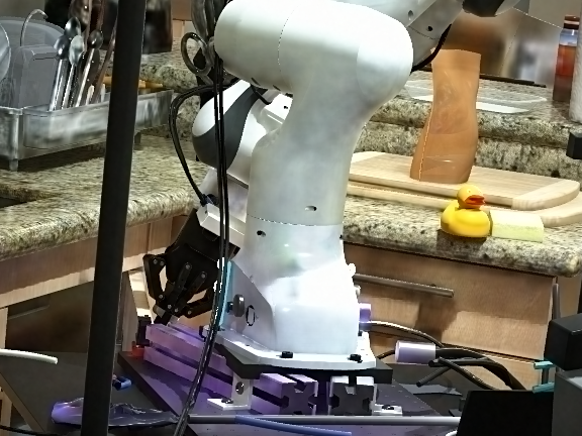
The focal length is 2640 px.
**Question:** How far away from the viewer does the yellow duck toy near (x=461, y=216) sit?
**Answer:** 3.53 m.

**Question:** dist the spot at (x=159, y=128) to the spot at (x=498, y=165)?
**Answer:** 0.57 m.

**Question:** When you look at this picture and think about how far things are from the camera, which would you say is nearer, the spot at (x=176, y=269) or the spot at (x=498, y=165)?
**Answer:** The spot at (x=176, y=269).

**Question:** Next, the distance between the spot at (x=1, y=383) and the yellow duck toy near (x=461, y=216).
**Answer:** 0.81 m.

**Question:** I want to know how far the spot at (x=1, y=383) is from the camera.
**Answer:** 2.97 m.

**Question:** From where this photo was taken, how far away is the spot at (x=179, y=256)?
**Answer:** 3.45 m.

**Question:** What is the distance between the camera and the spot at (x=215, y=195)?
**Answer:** 3.43 m.

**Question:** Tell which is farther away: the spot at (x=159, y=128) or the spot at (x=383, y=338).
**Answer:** The spot at (x=159, y=128).

